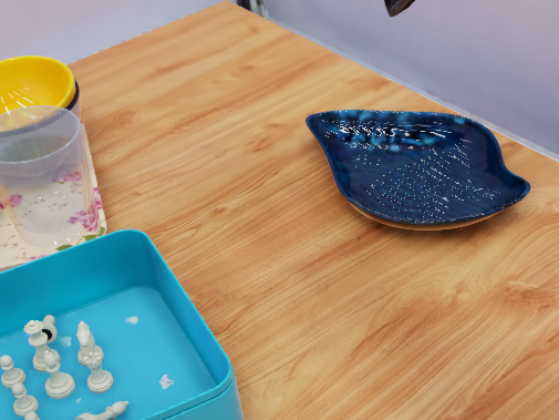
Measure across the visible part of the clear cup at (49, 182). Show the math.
Physical size ~ 11.6 cm
Edges: (13, 109), (78, 239)
Apparent size = sqrt((78 - 13)**2 + (239 - 109)**2) = 145 px
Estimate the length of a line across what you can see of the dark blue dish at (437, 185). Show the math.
Physical size ~ 16.1 cm
Edges: (329, 167), (515, 174)
Apparent size = sqrt((515 - 329)**2 + (174 - 167)**2) = 186 px
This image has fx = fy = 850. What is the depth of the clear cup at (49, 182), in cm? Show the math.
Depth = focal length * physical size / apparent size = 850 * 11.6 / 145 = 68.0 cm
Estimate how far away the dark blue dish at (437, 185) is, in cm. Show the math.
Depth = focal length * physical size / apparent size = 850 * 16.1 / 186 = 73.6 cm
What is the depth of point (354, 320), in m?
0.640
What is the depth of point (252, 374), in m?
0.606
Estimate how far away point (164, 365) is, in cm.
61.1
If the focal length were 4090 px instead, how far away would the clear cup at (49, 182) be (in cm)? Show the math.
Depth = focal length * physical size / apparent size = 4090 * 11.6 / 145 = 327.2 cm
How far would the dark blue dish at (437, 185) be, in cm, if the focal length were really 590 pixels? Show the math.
Depth = focal length * physical size / apparent size = 590 * 16.1 / 186 = 51.1 cm
